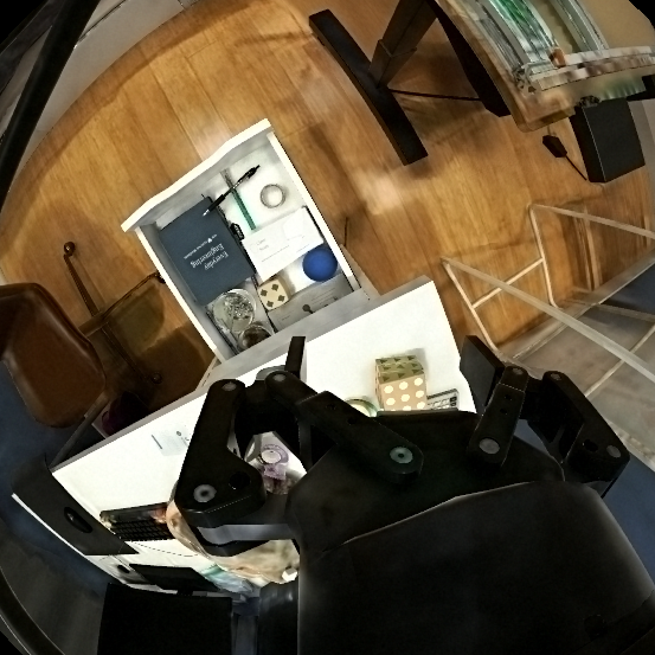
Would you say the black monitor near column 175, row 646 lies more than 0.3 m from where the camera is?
Yes
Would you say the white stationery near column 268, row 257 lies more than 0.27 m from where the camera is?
Yes
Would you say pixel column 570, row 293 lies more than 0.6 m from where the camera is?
Yes
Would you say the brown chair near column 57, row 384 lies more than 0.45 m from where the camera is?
Yes
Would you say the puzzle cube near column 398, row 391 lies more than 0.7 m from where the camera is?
No
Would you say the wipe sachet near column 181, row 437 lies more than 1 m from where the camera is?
No
